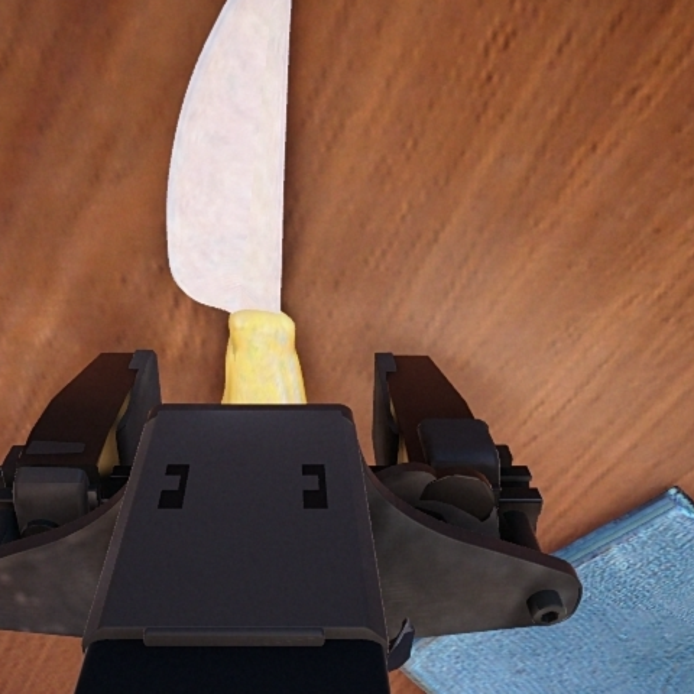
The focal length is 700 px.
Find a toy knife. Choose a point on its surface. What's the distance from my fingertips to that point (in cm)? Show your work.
Where the fingertips would meet: pixel (265, 382), depth ~ 16.7 cm
Toy knife: pixel (232, 239), depth ~ 15.8 cm
Ahead = object depth - fingertip depth = 15.8 - 16.7 = -0.9 cm
Right of the fingertips ~ -0.7 cm
Down from the fingertips ~ -3.3 cm
Straight-line distance = sqrt(ahead**2 + right**2 + down**2) = sqrt((-0.9)**2 + (-0.7)**2 + (-3.3)**2) = 3.5 cm
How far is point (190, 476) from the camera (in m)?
0.082
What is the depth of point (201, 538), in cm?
7.3
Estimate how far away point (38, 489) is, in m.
0.119
